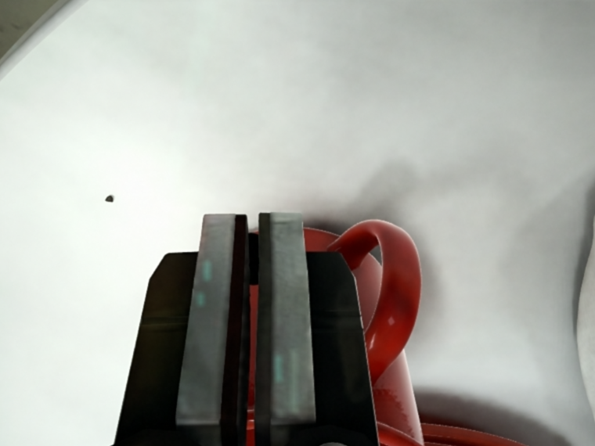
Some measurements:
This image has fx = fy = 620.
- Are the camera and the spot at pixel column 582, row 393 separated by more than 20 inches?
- No
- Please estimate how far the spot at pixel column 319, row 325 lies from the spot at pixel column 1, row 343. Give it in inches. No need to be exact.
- 9 inches
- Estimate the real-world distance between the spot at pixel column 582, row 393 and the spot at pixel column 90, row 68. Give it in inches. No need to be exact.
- 10 inches
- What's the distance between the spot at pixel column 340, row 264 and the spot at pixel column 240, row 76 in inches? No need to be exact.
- 4 inches
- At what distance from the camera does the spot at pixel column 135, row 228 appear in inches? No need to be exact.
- 9 inches
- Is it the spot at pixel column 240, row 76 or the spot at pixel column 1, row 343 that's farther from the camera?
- The spot at pixel column 1, row 343
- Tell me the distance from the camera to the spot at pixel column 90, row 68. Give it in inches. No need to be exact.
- 7 inches
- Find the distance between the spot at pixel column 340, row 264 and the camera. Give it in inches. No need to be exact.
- 3 inches
